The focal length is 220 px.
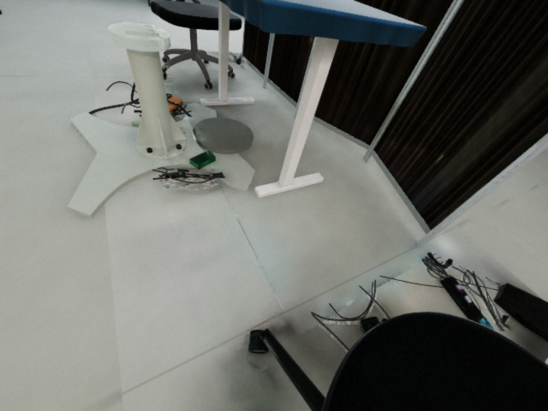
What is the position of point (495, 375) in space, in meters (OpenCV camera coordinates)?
(0.319, 0.245, 0.323)

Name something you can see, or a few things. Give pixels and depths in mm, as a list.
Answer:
- socket strip (474, 314): 869 mm
- chair (202, 13): 1490 mm

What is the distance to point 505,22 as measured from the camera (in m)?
0.78

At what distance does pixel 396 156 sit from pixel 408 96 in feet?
1.01

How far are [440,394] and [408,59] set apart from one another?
1.37 m

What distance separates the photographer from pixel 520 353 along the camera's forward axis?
1.154ft

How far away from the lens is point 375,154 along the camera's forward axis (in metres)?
1.41

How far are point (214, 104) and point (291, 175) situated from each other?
945mm

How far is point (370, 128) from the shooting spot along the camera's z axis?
1407 mm

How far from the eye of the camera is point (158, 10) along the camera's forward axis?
1.41 meters

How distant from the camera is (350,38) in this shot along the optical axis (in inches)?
23.87

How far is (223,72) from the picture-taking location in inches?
59.13

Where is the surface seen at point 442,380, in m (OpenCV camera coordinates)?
(0.230, 0.239, 0.306)

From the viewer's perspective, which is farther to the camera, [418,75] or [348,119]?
[348,119]

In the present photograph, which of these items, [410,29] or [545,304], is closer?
[410,29]

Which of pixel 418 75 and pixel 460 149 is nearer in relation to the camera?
pixel 460 149

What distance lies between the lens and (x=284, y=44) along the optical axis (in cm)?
164.0

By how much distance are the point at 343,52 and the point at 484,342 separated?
4.766 feet
